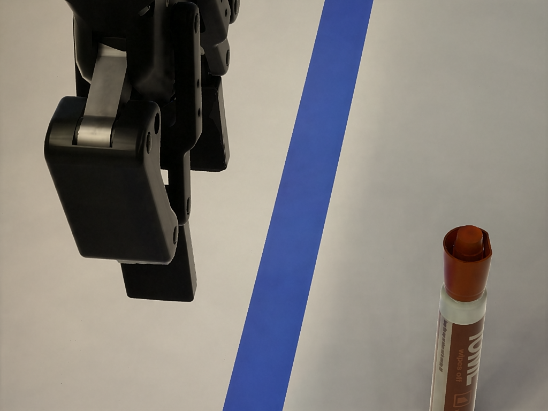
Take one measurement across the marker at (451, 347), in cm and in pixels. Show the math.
Actual size: about 1.7 cm
Opposite edges: (435, 346), (481, 350)
Apparent size = sqrt((481 - 435)^2 + (350 - 346)^2) = 46 px
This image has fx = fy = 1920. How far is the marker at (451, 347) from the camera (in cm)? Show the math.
Distance from the camera = focal length * actual size / apparent size = 1920 * 1.7 / 46 = 71.0 cm
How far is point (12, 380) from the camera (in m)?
0.79
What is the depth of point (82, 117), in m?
0.51
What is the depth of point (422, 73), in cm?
92.5
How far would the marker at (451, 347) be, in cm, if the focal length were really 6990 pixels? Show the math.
Distance from the camera = focal length * actual size / apparent size = 6990 * 1.7 / 46 = 258.3 cm
